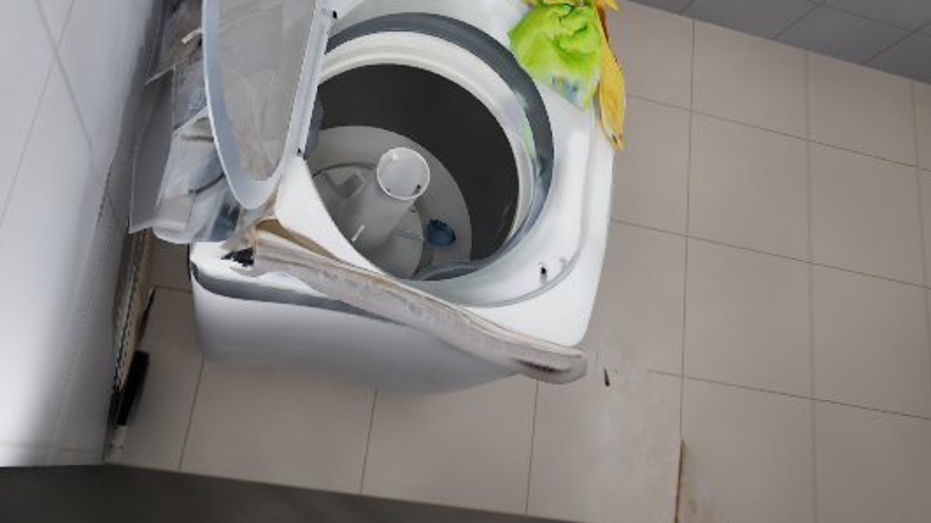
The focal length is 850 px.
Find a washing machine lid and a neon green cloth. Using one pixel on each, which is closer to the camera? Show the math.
Washing machine lid: at (255, 57), depth ≈ 97.4 cm
Neon green cloth: at (574, 35), depth ≈ 147.4 cm
Comparison: 97.4 < 147.4
Answer: washing machine lid
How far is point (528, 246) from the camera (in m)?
1.464
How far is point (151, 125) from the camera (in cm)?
127.1
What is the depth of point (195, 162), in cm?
117.3
